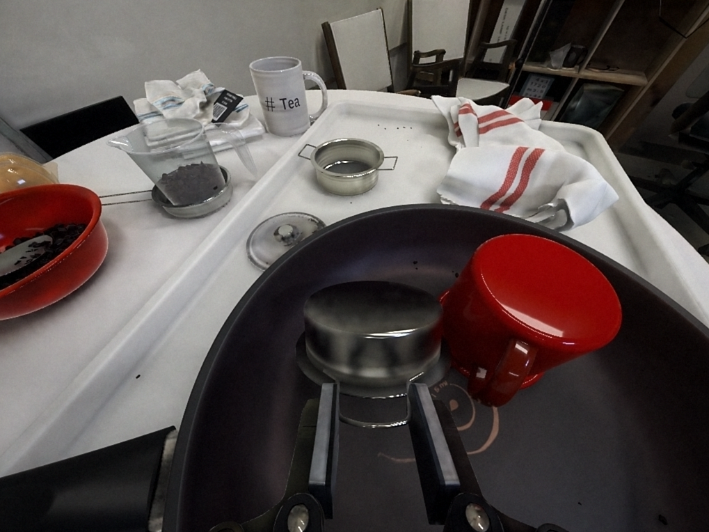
Query: what is distance of the white mug located at 271,73 to the camera
Result: 360 mm
Query: Which has the lower depth value, the steel pot located at 339,160 or the clear cup located at 180,175?
Result: The clear cup
Query: I need to know if the metal pot located at 380,316 is closer than 300 mm to the camera. True or false?
Result: True
Query: The spot at 467,235 vs the red bowl located at 76,209: is the first one nearer the camera? True or false?
Result: True
Query: Nearer to camera: the red mug located at 497,314, or the spot at 545,401?
Result: The red mug located at 497,314
Query: Estimate how far from the lens the spot at 554,503 is.
Result: 140 mm
Query: How far is the spot at 597,354 beyond the spot at 593,308 as seen from the camera?
Result: 58 mm
Query: Work out how far the spot at 95,146 is from the camera's viewpoint.
Result: 421 mm
